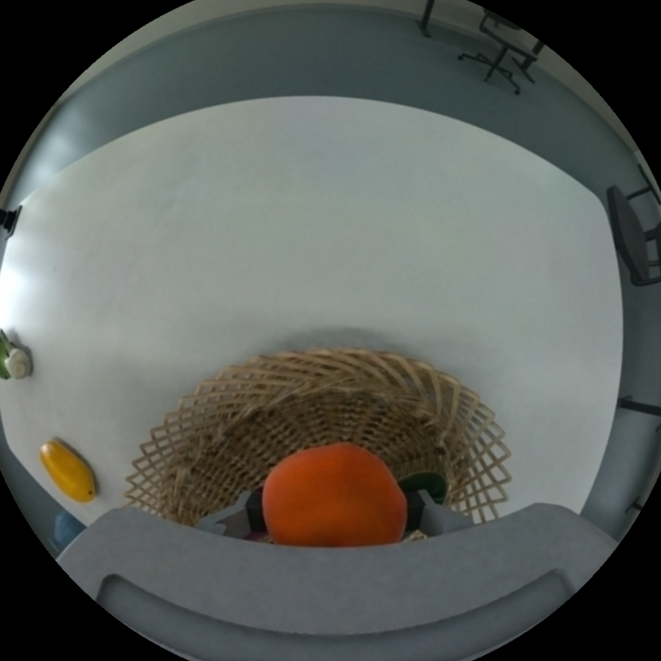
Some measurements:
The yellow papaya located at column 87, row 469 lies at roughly 157 mm from the camera.
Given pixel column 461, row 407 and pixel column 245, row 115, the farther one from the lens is pixel column 245, row 115.
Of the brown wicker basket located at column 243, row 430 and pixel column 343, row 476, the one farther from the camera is the brown wicker basket located at column 243, row 430.
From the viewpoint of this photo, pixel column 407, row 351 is 171 mm away.
